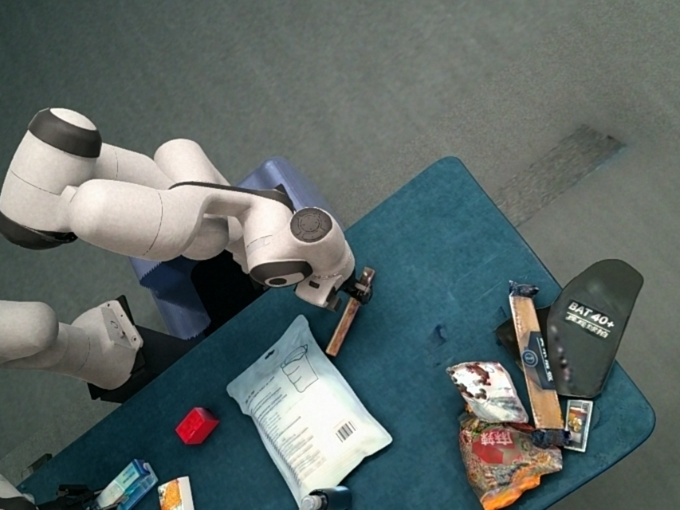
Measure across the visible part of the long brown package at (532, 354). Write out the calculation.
Actual size ≈ 30.3 cm
Edges: (517, 282), (553, 445)
Size in the image = sqrt((553 - 517)^2 + (445 - 282)^2) = 167 px
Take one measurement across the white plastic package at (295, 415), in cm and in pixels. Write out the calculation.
Actual size ≈ 22.0 cm
Edges: (262, 440), (345, 380)
Size in the image = sqrt((345 - 262)^2 + (440 - 380)^2) = 102 px
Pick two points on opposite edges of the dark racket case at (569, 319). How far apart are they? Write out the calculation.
Actual size ≈ 15.6 cm
Edges: (540, 308), (621, 339)
Size in the image = sqrt((621 - 540)^2 + (339 - 308)^2) = 87 px
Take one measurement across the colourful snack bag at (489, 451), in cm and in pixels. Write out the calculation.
Actual size ≈ 14.1 cm
Edges: (466, 468), (529, 425)
Size in the image = sqrt((529 - 466)^2 + (468 - 425)^2) = 76 px
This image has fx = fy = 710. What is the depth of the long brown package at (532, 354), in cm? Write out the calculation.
Distance from the camera = focal length * actual size / size in the image = 710 * 30.3 / 167 = 128.8 cm
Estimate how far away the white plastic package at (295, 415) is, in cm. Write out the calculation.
Distance from the camera = focal length * actual size / size in the image = 710 * 22.0 / 102 = 153.1 cm
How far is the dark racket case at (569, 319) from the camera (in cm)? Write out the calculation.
Distance from the camera = focal length * actual size / size in the image = 710 * 15.6 / 87 = 127.3 cm
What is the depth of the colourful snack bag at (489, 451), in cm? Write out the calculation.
Distance from the camera = focal length * actual size / size in the image = 710 * 14.1 / 76 = 131.7 cm
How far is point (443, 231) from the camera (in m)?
1.505
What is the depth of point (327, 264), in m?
1.254
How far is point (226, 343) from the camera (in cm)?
163.0
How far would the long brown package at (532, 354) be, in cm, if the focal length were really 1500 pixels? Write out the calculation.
Distance from the camera = focal length * actual size / size in the image = 1500 * 30.3 / 167 = 272.2 cm
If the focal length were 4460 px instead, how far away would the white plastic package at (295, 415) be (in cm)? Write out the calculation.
Distance from the camera = focal length * actual size / size in the image = 4460 * 22.0 / 102 = 962.0 cm
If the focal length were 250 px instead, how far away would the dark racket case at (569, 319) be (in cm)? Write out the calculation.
Distance from the camera = focal length * actual size / size in the image = 250 * 15.6 / 87 = 44.8 cm
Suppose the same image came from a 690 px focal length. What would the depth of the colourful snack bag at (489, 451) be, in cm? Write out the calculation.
Distance from the camera = focal length * actual size / size in the image = 690 * 14.1 / 76 = 128.0 cm
